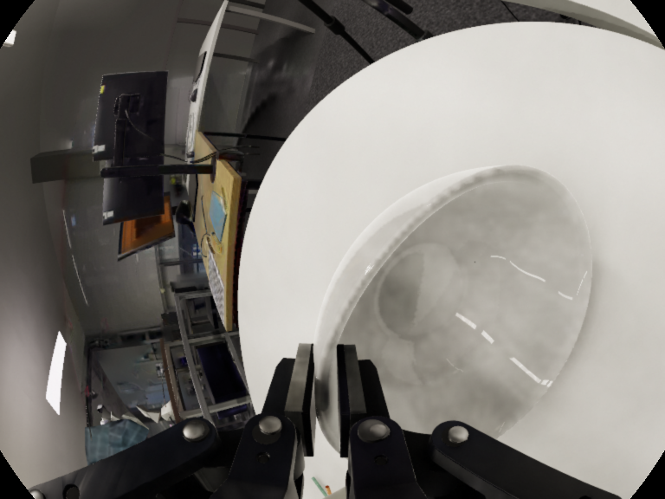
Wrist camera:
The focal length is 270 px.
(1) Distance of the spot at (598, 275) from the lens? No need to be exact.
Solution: 0.10 m
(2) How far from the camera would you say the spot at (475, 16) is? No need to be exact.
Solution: 0.67 m
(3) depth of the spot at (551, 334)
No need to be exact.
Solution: 0.12 m
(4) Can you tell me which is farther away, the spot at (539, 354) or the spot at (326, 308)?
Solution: the spot at (539, 354)
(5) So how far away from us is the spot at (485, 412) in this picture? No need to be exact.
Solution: 0.13 m
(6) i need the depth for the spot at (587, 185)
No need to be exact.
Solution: 0.11 m
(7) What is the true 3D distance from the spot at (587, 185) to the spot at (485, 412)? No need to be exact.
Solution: 0.15 m
